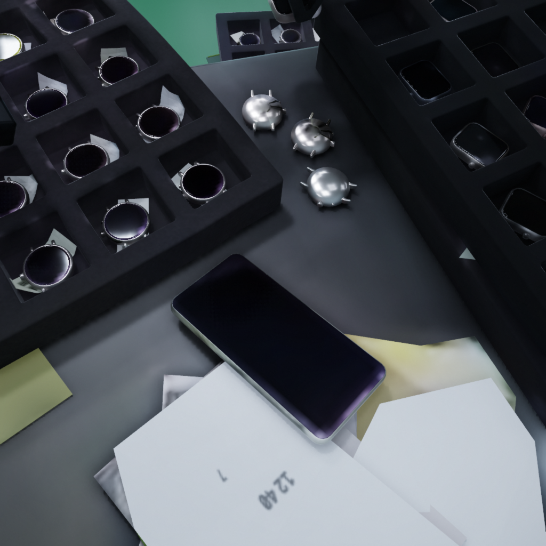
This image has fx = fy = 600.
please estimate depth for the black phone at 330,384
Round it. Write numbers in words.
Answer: forty-four centimetres
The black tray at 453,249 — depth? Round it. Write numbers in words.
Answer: forty-nine centimetres
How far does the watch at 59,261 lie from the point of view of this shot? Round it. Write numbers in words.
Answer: forty-eight centimetres
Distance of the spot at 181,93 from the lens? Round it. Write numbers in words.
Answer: fifty-five centimetres
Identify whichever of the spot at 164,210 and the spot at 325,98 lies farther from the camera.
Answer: the spot at 325,98
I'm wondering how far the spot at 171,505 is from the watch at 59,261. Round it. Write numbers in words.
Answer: twenty-one centimetres
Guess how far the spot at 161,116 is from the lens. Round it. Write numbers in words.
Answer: fifty-five centimetres
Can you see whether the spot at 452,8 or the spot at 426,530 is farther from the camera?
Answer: the spot at 452,8
